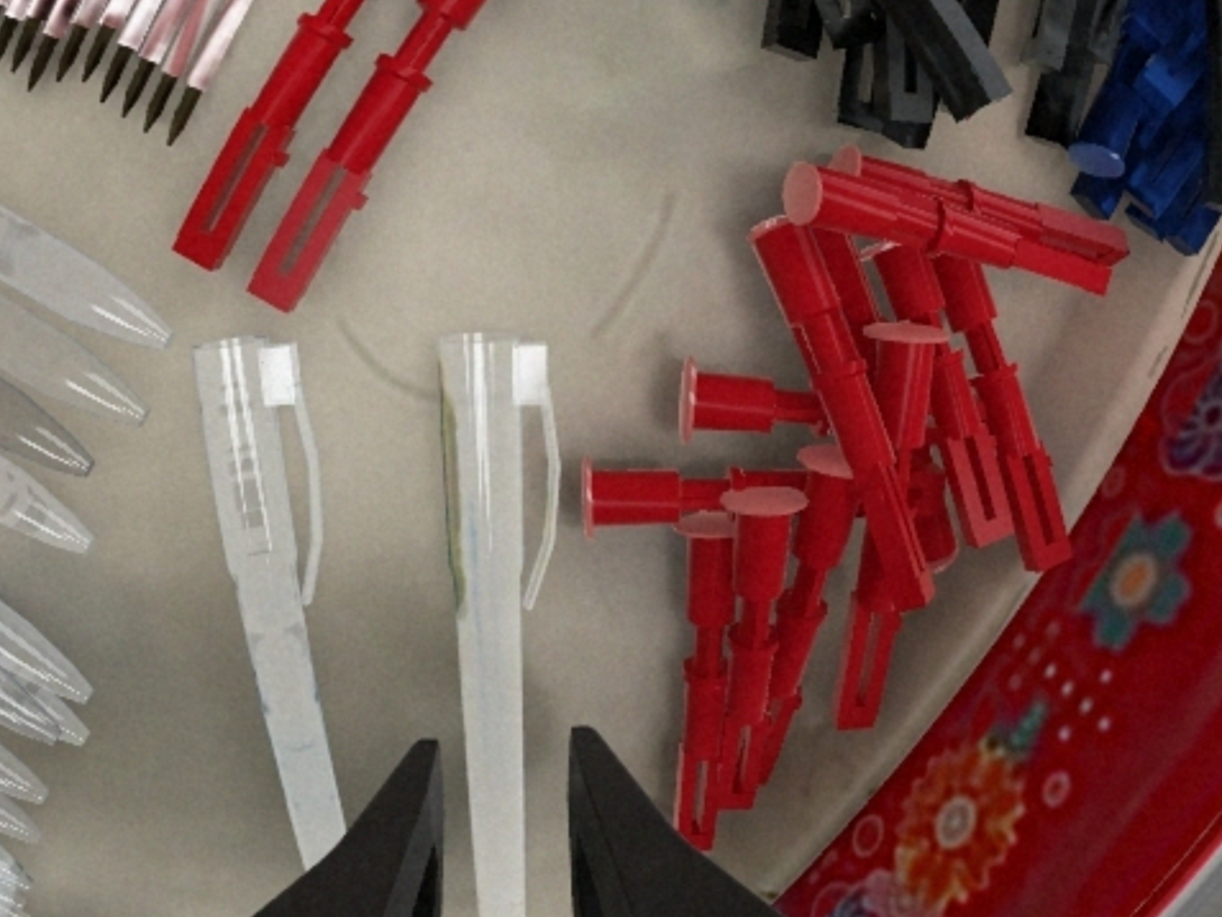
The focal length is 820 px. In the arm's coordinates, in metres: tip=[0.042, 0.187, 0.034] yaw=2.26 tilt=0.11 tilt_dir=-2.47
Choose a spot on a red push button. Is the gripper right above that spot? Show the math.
Red push button: at (708, 546)
Where the gripper would land: (504, 735)
Error right in the image: about 0.027 m
Error up in the image: about 0.032 m
Image right, in the arm's axes = (cos(yaw), sin(yaw)) = (cos(2.26), sin(2.26)) = (-0.636, 0.772)
Image up, in the arm's axes = (-sin(yaw), cos(yaw)) = (-0.772, -0.636)
Move = error right * image right + error up * image up = 0.027 * (-0.636, 0.772) + 0.032 * (-0.772, -0.636) = (-0.042, 0.000) m
Goal = tip + move = (0.042, 0.187) + (-0.042, 0.000) = (0.000, 0.187) m
Length of the move = sqrt((-0.042)^2 + 0.000^2) = 0.042 m
Lined up (within 0.02 m)? 0.042 >= 0.02, so no
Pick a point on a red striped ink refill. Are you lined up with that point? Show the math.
Red striped ink refill: at (170, 21)
Where the gripper would land: (504, 735)
Error right in the image: about -0.040 m
Error up in the image: about 0.101 m
Image right, in the arm's axes = (cos(yaw), sin(yaw)) = (cos(2.26), sin(2.26)) = (-0.636, 0.772)
Image up, in the arm's axes = (-sin(yaw), cos(yaw)) = (-0.772, -0.636)
Move = error right * image right + error up * image up = -0.040 * (-0.636, 0.772) + 0.101 * (-0.772, -0.636) = (-0.053, -0.095) m
Goal = tip + move = (0.042, 0.187) + (-0.053, -0.095) = (-0.011, 0.092) m
Length of the move = sqrt((-0.053)^2 + (-0.095)^2) = 0.109 m
Lined up (within 0.02 m)? 0.109 >= 0.02, so no
